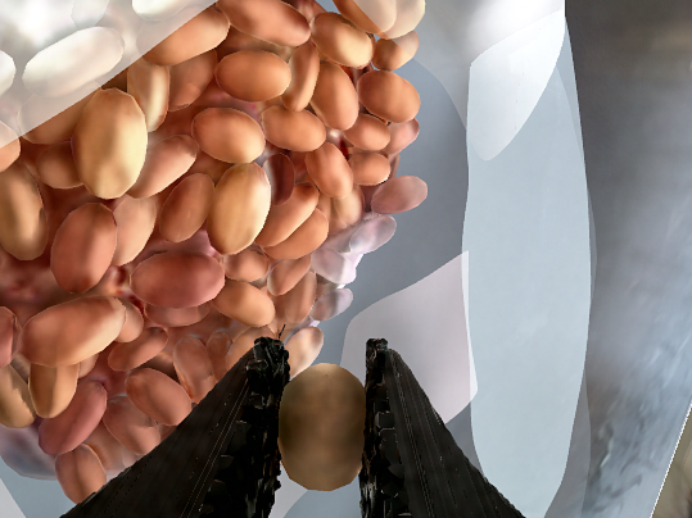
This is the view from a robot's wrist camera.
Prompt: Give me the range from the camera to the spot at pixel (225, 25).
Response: 120 mm from the camera.

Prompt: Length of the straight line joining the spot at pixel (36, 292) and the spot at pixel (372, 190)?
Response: Roughly 83 mm.

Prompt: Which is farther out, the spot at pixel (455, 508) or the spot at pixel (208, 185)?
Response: The farther one is the spot at pixel (208, 185).

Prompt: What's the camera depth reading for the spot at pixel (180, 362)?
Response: It's about 152 mm away.

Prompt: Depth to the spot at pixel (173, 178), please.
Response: Close to 127 mm.

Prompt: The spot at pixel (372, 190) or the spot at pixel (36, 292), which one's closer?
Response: Closer: the spot at pixel (36, 292)

